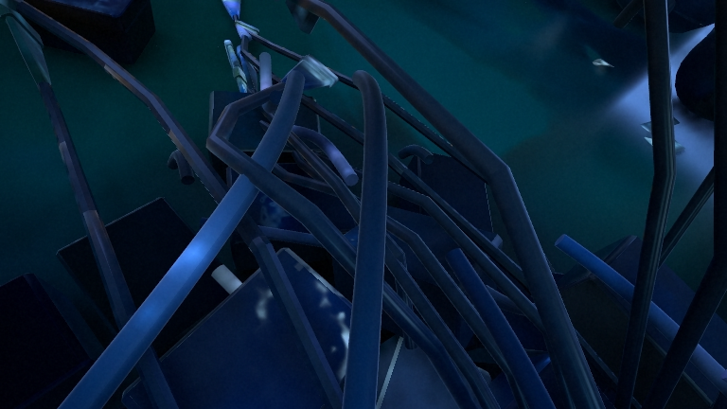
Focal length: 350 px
How much more distant from the viewpoint is the spot at pixel (702, 257) than the spot at pixel (49, 306) in inches? Return JSON.

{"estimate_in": 5.1}

Report the depth value at the spot at pixel (11, 102). Use inches. Return JSON.

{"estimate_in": 6.7}

Can you tell how far the spot at pixel (540, 124) is from the camera in inches? Return JSON.

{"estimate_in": 10.7}

Report the point-to-point distance between the spot at pixel (540, 124) and the spot at pixel (49, 306). Use inches. Return JSON.

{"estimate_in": 11.8}

Could you work out the distance between the spot at pixel (581, 130) and the spot at pixel (11, 102) in inches? Return JSON.

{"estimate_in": 14.3}

Can you tell how far the spot at pixel (581, 130) is from the camera in inches? Return JSON.

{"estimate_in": 11.1}

What's the camera's distance to the spot at pixel (535, 400) in inches? Return JSON.

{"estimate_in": 2.5}

